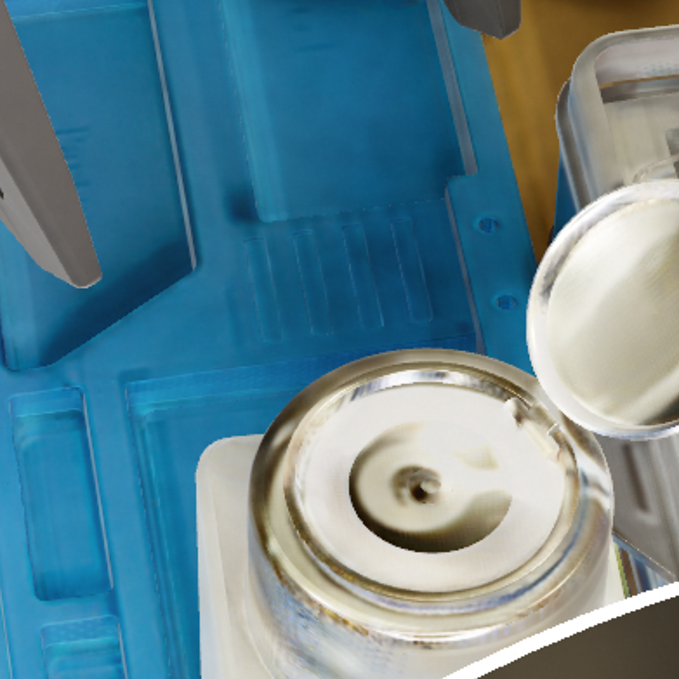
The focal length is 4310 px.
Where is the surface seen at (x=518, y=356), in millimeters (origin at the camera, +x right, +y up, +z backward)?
(26, -3, -637)

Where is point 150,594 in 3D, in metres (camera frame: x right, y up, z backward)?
(-0.027, -0.036, -0.617)

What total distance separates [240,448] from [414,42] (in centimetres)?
16.7

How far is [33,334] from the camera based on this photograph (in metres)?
0.654

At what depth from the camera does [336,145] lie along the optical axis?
26.66 inches

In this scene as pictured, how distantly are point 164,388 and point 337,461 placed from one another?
0.135 m

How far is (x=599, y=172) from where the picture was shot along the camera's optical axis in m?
0.612

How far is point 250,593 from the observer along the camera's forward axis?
518mm

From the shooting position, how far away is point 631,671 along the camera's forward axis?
29.2cm

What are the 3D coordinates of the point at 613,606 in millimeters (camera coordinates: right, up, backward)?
(19, -18, -295)

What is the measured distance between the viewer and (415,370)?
1.696ft

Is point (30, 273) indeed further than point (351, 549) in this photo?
Yes

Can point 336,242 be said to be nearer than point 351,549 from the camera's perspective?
No

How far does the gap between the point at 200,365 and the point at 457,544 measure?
14.5 cm

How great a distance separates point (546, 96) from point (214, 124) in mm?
55

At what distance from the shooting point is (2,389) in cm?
64.0

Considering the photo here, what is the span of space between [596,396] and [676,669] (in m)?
0.218

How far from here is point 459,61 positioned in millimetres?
673

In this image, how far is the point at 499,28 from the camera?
1.875 feet

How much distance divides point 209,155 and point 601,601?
17.1 cm
